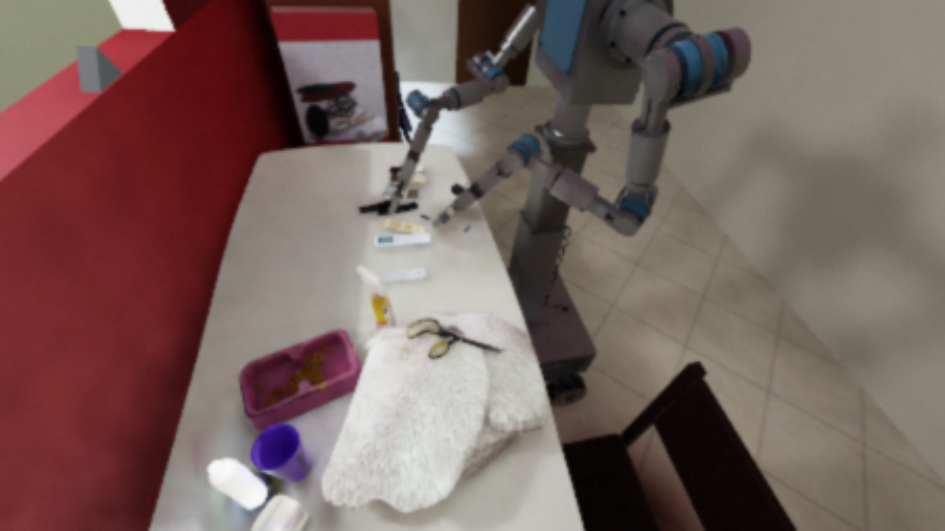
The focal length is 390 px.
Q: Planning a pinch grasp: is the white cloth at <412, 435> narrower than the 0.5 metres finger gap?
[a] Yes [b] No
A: a
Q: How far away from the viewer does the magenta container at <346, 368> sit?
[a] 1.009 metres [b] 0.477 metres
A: a
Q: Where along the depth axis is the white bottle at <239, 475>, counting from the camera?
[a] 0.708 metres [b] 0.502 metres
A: a
